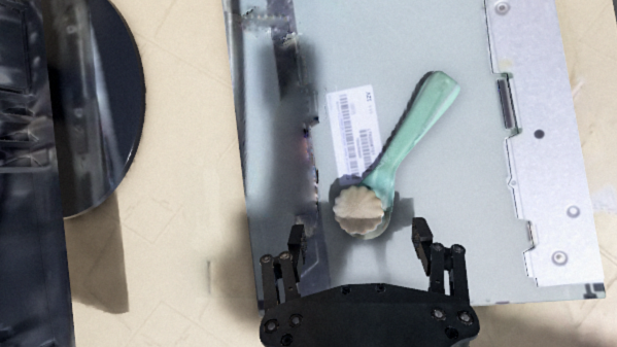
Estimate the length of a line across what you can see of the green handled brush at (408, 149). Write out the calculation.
Real size ≈ 13.6 cm
Opposite edges: (346, 231), (459, 84)
Size in the image = sqrt((459 - 346)^2 + (231 - 84)^2) = 185 px
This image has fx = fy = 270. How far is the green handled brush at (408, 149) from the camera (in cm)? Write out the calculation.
Distance from the camera = focal length * real size / size in the image = 270 * 13.6 / 185 = 19.8 cm
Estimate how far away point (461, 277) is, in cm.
12.9
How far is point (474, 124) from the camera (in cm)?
20.6
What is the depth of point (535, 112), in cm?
19.7
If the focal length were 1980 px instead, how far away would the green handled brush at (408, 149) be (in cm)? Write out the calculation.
Distance from the camera = focal length * real size / size in the image = 1980 * 13.6 / 185 = 145.6 cm
